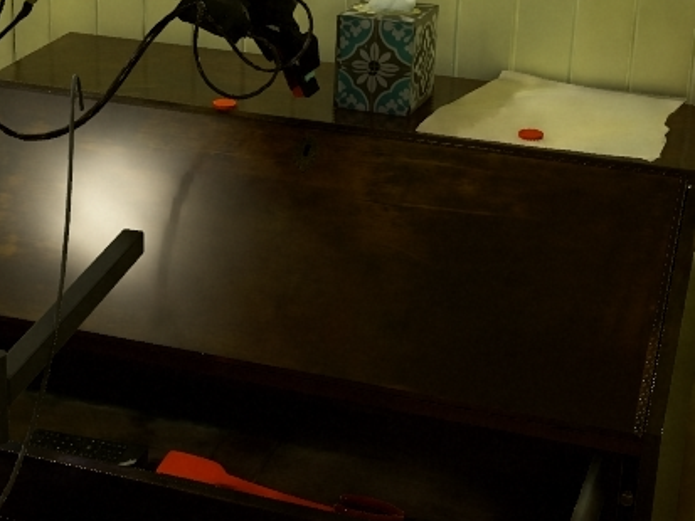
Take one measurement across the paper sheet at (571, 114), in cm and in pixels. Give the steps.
True size ≈ 28.5 cm
Endpoints: (456, 100), (666, 126)
Size in the image = √((666 - 456)² + (126 - 100)²) = 212 px
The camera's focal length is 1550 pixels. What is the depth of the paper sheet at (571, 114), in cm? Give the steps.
Distance = focal length · true size / size in the image = 1550 · 28.5 / 212 = 208.4 cm
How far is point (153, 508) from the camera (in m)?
1.782
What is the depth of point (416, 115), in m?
2.094
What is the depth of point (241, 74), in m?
2.256
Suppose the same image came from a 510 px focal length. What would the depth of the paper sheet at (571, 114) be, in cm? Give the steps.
Distance = focal length · true size / size in the image = 510 · 28.5 / 212 = 68.6 cm
